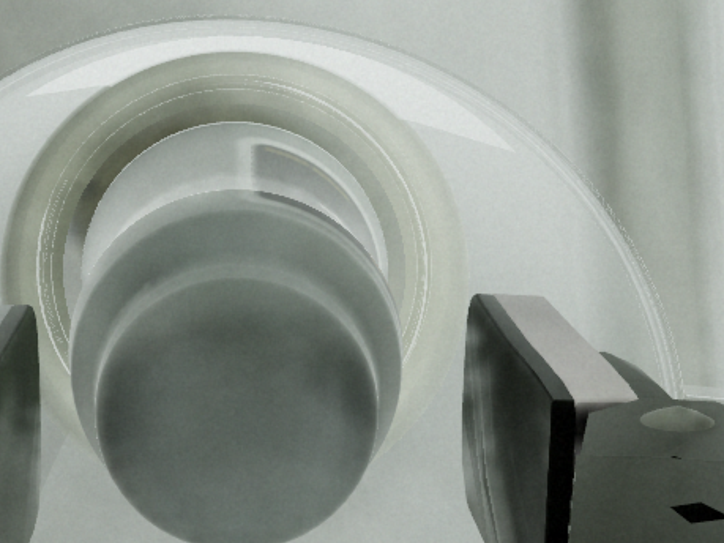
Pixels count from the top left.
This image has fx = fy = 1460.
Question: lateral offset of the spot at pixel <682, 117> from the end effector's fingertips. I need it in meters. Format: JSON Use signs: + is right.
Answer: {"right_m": 0.056}

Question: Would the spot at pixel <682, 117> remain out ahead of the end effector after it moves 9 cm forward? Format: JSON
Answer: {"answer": false}

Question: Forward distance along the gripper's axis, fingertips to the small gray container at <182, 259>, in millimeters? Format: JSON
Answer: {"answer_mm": 8}

